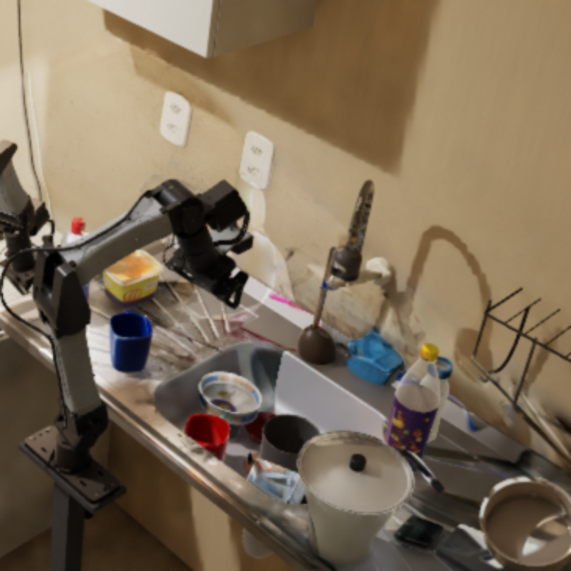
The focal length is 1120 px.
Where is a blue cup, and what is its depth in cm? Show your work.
Location: (136, 353)
Edge pixels: (131, 310), (131, 372)
Apparent size = 372 - 310 = 62 px
Real size: about 12.6 cm
Distance = focal length * real size / apparent size = 1120 * 12.6 / 62 = 227.6 cm
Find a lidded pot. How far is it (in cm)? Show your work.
Location: (375, 478)
Edge pixels: (301, 472), (411, 472)
Apparent size = 411 - 301 = 110 px
Real size: about 18.6 cm
Distance = focal length * real size / apparent size = 1120 * 18.6 / 110 = 189.4 cm
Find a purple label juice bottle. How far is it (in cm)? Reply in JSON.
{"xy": [418, 404], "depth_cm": 201.0}
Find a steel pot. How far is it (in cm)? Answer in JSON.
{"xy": [531, 539], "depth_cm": 194.2}
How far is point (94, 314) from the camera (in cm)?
245.3
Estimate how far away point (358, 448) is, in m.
1.909
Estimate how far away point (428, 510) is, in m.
2.039
